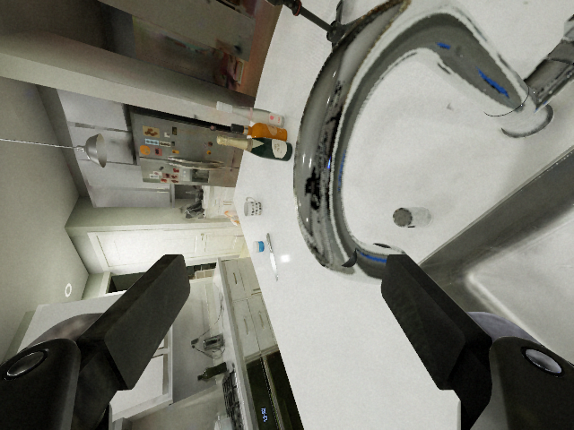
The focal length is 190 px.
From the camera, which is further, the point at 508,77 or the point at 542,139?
the point at 542,139

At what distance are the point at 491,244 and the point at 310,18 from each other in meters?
0.743

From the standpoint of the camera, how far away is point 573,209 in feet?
1.267

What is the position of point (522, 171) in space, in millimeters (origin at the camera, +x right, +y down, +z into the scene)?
(362, -67, 294)

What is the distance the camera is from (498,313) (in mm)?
475

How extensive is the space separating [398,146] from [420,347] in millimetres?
499

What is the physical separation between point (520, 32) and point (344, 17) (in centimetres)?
48.3

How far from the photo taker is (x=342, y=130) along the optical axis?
0.376 ft

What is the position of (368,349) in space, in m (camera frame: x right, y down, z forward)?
(0.227, 0.378, 0.535)

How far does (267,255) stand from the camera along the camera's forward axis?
111.3 cm

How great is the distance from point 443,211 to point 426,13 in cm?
36.6

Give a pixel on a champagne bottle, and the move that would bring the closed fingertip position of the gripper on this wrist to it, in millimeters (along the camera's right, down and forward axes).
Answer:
(263, 144), offset (-98, -312, 695)

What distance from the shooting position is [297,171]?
124 millimetres

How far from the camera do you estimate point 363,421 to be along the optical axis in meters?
0.550

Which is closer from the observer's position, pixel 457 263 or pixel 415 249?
pixel 415 249

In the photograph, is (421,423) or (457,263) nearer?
(421,423)

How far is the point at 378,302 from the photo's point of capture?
1.662ft

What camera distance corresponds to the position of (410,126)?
0.432 metres
